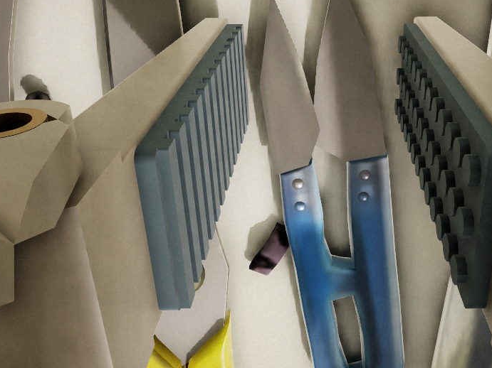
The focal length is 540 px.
Q: Where's point <95, 87> relative to the claw, left or right?
A: Left
Q: Is the closest approach of the TCP's axis to point <408, 220> within 0.03m?
A: No
Q: Tell me how much farther the gripper must advance to line up with point <95, 87>.
A: 0.008m
Q: What depth does the camera see point <408, 220> at?
A: 0.125m
